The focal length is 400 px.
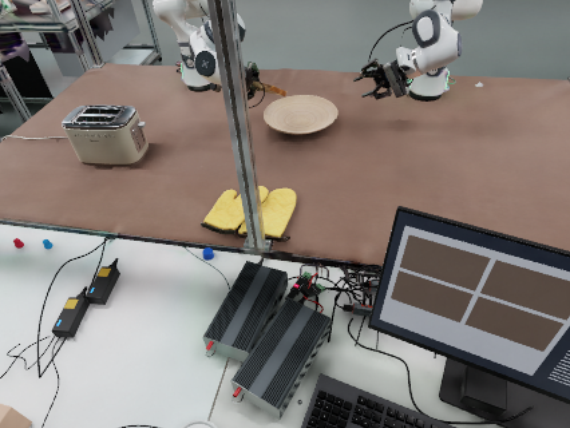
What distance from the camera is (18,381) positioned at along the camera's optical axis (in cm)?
91.2

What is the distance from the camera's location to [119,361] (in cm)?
93.7

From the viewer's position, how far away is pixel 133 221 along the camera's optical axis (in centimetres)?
127.4

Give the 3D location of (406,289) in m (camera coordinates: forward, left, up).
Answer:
(0.750, -0.228, -0.143)

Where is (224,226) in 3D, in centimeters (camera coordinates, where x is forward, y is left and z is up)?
(120.3, 18.5, -3.9)

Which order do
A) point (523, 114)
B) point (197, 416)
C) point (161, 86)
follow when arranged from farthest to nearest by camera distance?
point (161, 86)
point (523, 114)
point (197, 416)

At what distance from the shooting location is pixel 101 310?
1.044m

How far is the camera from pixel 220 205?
1281mm

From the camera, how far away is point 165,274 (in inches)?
44.19

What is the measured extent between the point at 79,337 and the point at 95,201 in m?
0.528

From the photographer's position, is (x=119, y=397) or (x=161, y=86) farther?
(x=161, y=86)

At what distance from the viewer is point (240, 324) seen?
92.9 centimetres

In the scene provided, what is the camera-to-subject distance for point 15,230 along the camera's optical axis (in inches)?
50.60

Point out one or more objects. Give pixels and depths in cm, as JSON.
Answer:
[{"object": "monitor", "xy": [543, 327], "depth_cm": 66.6}, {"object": "round beige plate", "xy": [297, 114], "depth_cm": 167.3}, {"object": "power supply", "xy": [295, 339], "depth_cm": 89.5}, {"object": "keyboard", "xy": [328, 421], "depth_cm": 80.3}]

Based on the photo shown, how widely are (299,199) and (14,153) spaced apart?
3.943ft

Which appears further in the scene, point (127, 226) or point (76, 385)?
point (127, 226)

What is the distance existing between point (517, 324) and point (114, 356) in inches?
34.13

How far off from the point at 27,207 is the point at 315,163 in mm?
1011
